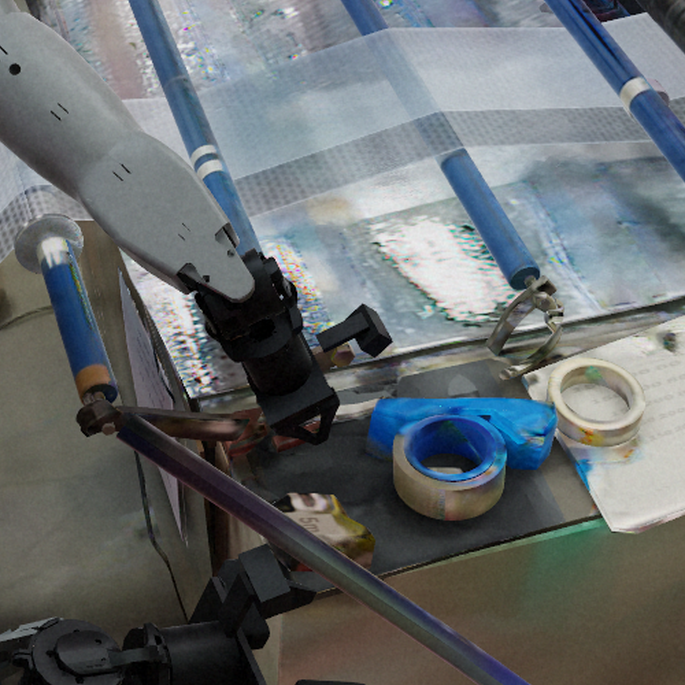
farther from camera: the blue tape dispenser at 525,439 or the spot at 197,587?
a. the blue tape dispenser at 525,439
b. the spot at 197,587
b. the spot at 197,587
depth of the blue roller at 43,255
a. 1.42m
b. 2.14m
a. 1.42m
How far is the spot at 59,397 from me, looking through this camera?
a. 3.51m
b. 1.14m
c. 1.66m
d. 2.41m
d. 2.41m
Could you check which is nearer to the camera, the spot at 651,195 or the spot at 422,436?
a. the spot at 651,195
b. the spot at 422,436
b. the spot at 422,436
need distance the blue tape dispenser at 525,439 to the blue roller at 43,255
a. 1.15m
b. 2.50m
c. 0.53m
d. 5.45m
c. 0.53m
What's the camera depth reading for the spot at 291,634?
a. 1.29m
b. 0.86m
a. 1.29m
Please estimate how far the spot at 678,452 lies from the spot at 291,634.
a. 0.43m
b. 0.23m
a. 0.43m
